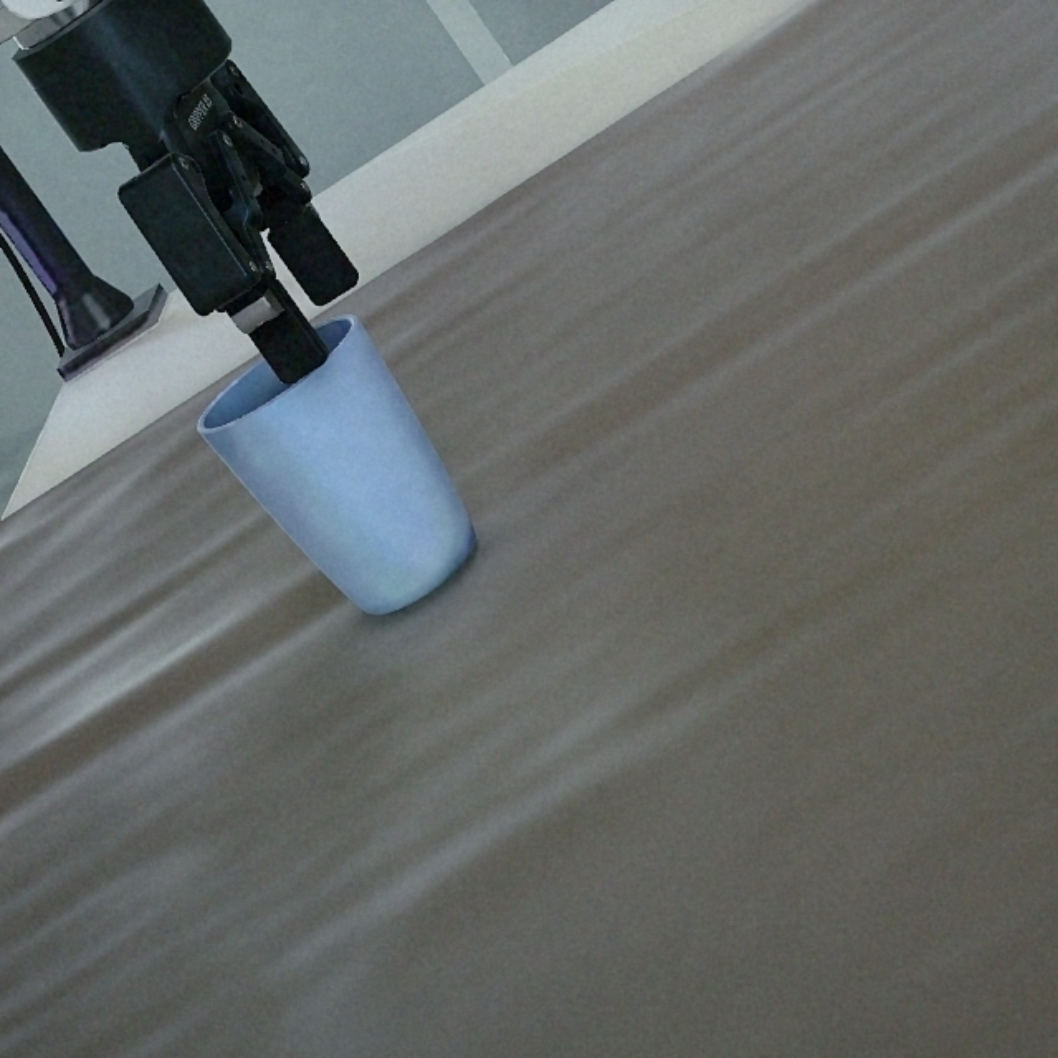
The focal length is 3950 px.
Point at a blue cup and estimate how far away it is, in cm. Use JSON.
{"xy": [347, 468], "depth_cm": 156.7}
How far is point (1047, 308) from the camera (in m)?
1.436
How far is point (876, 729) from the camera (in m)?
1.201
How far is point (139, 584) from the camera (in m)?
1.896
